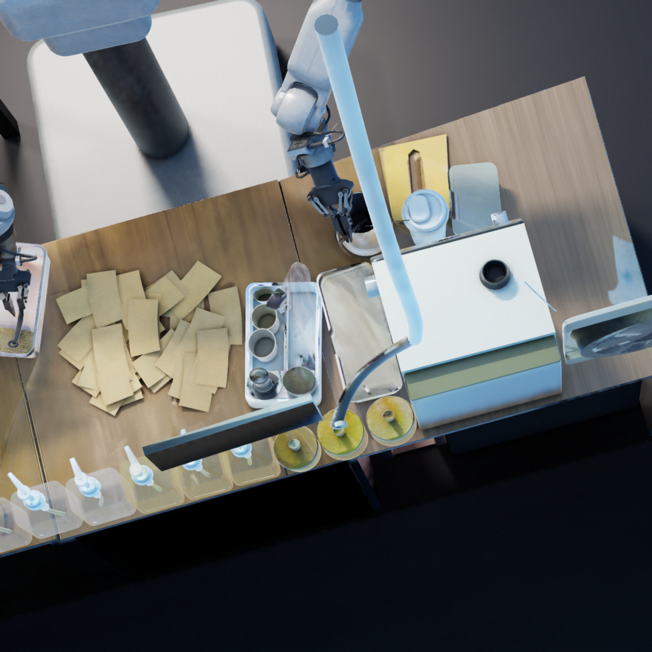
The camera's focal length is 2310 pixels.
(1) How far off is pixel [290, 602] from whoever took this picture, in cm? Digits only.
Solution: 527
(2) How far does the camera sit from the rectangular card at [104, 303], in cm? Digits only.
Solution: 468
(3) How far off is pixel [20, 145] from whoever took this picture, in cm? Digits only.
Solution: 559
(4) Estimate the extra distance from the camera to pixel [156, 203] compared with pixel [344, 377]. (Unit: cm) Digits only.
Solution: 71
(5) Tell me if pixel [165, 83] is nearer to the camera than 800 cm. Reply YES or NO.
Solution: YES
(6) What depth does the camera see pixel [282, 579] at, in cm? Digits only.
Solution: 528
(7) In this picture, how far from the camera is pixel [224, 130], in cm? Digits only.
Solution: 527
